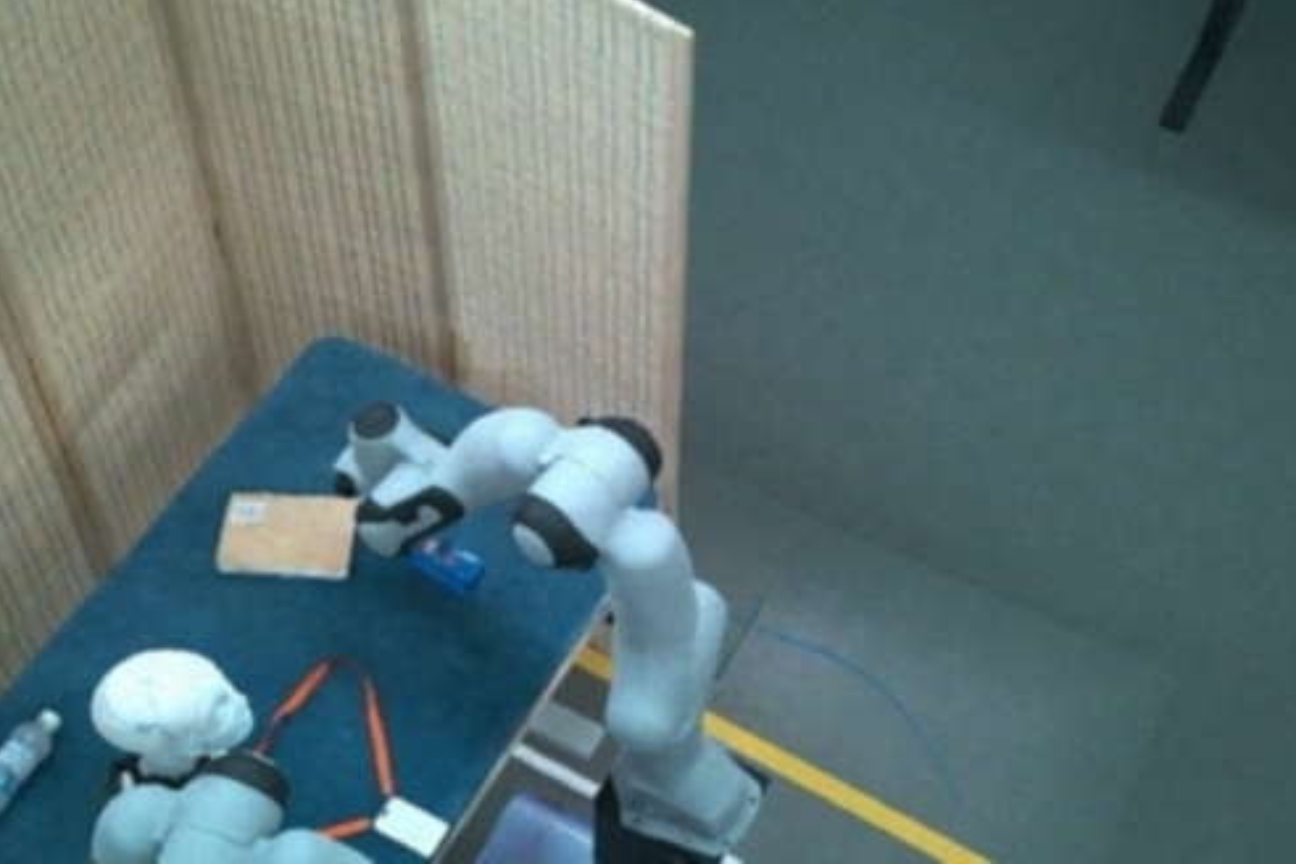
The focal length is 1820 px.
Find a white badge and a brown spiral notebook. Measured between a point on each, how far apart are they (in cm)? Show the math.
White badge: pixel (428, 838), depth ≈ 264.3 cm
Brown spiral notebook: pixel (259, 538), depth ≈ 294.7 cm
Gap across the image ≈ 51.8 cm
Depth gap = 294.7 - 264.3 = 30.4 cm
Distance = √(gap across the image² + depth gap²) = √(51.8² + 30.4²) = 60.1 cm
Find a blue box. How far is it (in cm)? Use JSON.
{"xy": [454, 562], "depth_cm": 277.1}
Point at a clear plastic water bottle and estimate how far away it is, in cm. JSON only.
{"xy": [1, 781], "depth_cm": 262.0}
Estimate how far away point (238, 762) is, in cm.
205.1
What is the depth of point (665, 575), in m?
2.226
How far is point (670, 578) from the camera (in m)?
2.234
